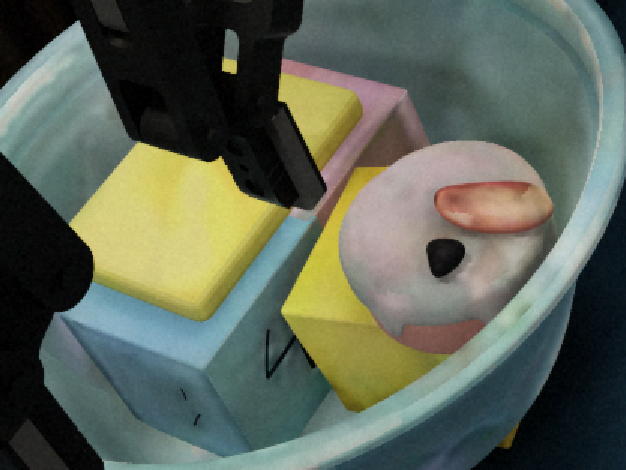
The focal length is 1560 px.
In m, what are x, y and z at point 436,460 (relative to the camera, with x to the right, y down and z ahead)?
(0.039, 0.071, 0.505)

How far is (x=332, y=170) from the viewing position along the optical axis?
561 mm

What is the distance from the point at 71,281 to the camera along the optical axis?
0.25 metres

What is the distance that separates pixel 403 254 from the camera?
19.08 inches

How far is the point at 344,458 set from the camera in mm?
451

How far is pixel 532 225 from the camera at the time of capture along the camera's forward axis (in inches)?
18.54

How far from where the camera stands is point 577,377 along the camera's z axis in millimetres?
557

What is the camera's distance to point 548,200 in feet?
1.55

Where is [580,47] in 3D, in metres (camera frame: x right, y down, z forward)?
(0.093, -0.065, 0.539)

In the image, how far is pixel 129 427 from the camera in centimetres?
60.2

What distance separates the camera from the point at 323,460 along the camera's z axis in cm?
45.0

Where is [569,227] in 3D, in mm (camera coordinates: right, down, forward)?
(78, -2, 472)
